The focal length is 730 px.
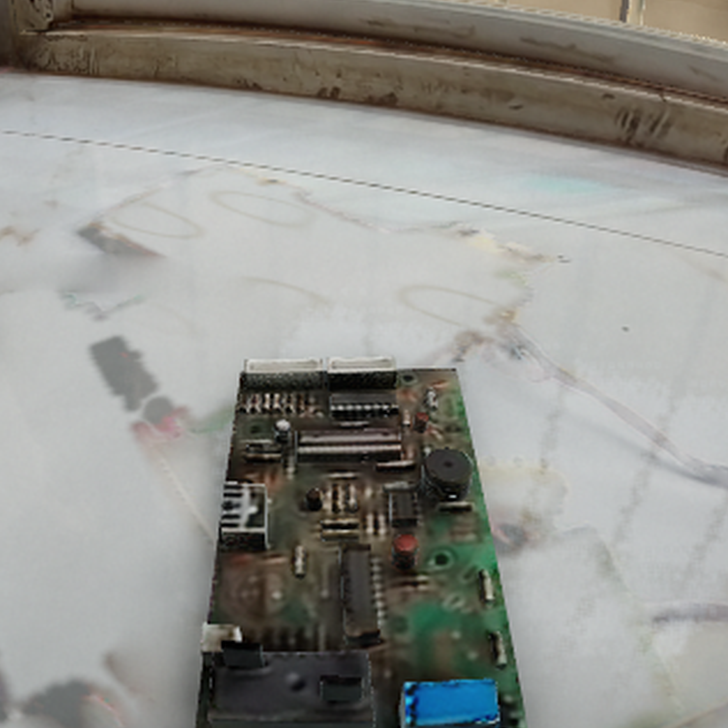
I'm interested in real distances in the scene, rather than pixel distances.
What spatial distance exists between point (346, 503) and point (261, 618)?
0.039 m

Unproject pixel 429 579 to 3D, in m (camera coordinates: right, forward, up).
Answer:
(0.015, 0.163, -0.049)

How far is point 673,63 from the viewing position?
1.247 feet

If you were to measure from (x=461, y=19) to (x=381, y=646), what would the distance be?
375 mm

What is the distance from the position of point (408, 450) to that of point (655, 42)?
1.047 ft

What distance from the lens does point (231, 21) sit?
452 millimetres

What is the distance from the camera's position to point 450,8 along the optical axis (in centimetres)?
40.4

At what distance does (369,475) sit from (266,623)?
50 millimetres

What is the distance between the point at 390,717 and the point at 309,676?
0.079 ft

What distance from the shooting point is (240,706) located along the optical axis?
0.389 feet

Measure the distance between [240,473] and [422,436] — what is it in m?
0.050

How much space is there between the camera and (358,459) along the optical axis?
190 mm

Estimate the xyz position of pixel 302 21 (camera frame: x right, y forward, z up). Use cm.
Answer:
(-3.8, 43.8, 22.1)

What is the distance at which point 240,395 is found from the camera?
208 mm

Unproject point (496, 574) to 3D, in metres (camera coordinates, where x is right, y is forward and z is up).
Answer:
(0.031, 0.164, -0.049)

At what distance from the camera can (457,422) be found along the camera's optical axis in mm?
204

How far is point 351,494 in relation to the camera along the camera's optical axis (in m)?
0.180

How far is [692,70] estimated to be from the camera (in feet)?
1.242
